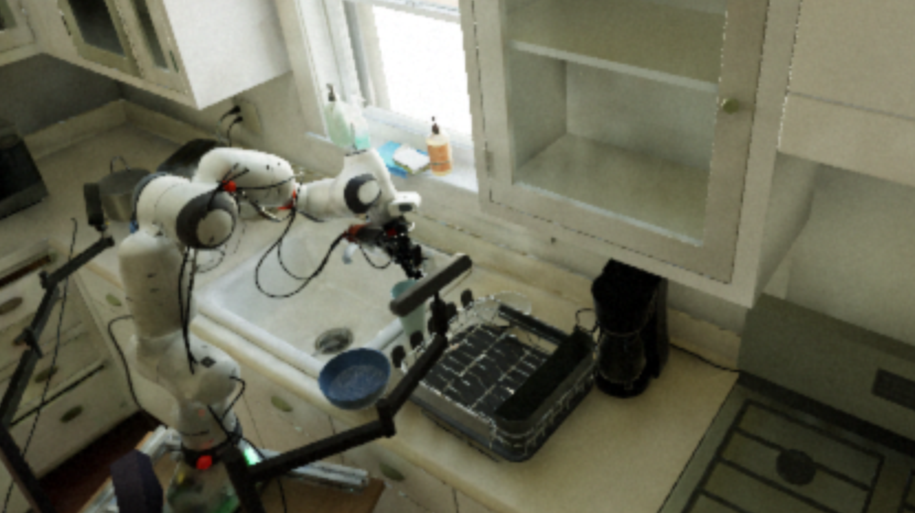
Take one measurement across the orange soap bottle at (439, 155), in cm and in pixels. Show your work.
Real span ≈ 12.5 cm
Opposite edges: (436, 134), (443, 175)
Span in the image = sqrt((443 - 436)^2 + (175 - 134)^2) = 42 px
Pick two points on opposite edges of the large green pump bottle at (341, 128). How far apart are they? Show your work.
Real span ≈ 14.4 cm
Opposite edges: (334, 101), (346, 147)
Span in the image = sqrt((346 - 334)^2 + (147 - 101)^2) = 48 px
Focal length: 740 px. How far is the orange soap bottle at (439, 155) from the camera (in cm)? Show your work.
Distance from the camera = focal length * real span / span in the image = 740 * 12.5 / 42 = 220.2 cm
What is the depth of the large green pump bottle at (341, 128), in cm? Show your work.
Distance from the camera = focal length * real span / span in the image = 740 * 14.4 / 48 = 222.0 cm
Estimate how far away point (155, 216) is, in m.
1.324
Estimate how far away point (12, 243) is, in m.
2.362
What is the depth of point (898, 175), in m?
1.041
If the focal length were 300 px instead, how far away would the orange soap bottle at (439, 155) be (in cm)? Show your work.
Distance from the camera = focal length * real span / span in the image = 300 * 12.5 / 42 = 89.3 cm
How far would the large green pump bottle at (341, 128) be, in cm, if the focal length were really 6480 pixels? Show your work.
Distance from the camera = focal length * real span / span in the image = 6480 * 14.4 / 48 = 1944.0 cm
